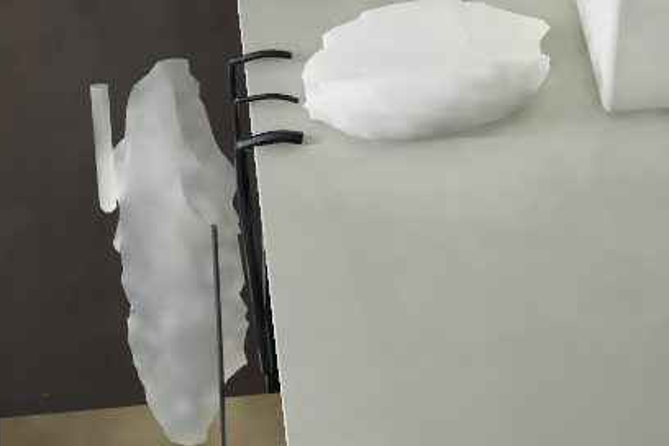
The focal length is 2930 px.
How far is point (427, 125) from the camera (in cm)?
174.7
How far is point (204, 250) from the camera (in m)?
2.01
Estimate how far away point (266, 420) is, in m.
2.19
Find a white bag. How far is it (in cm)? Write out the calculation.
Position in the image: (405, 91)
Edges: (303, 80), (549, 56)
Span in pixels = √((549 - 303)² + (80 - 56)²) = 247 px
True span ≈ 14.9 cm
Depth = focal length × true span / span in pixels = 2930 × 14.9 / 247 = 176.7 cm
